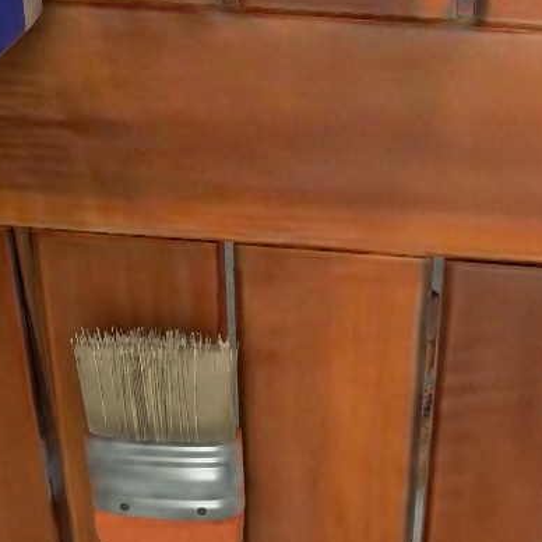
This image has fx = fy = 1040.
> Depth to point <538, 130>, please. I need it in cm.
about 19.7 cm
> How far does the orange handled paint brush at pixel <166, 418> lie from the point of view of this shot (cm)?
about 23.0 cm
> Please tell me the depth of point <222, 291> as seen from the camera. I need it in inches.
about 9.0 in
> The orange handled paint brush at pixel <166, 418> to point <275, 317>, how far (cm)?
about 3.3 cm
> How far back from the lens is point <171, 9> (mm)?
about 195 mm
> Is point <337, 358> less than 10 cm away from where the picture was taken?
no
